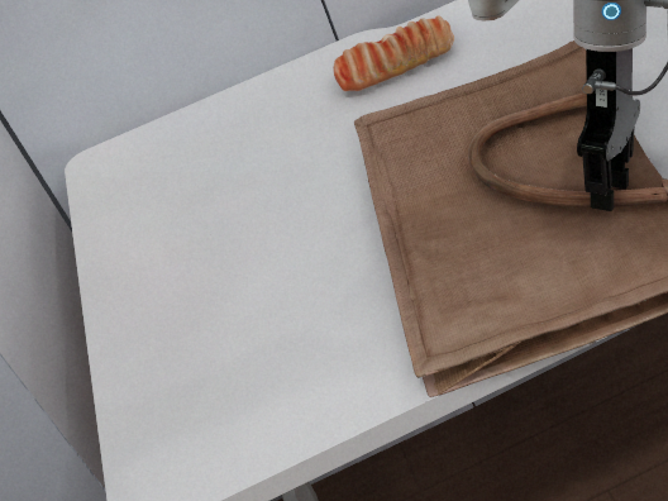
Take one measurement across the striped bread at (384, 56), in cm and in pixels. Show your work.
True span ≈ 14.4 cm
Endpoints: (335, 77), (450, 29)
Span in the image = √((450 - 335)² + (77 - 29)²) = 125 px
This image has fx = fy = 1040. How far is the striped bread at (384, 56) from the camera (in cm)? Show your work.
Distance from the camera = focal length × true span / span in the image = 1040 × 14.4 / 125 = 119.8 cm
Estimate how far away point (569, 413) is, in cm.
169.8
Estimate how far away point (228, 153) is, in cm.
118.1
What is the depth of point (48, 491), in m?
0.963
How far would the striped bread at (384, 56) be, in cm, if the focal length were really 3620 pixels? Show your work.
Distance from the camera = focal length × true span / span in the image = 3620 × 14.4 / 125 = 417.0 cm
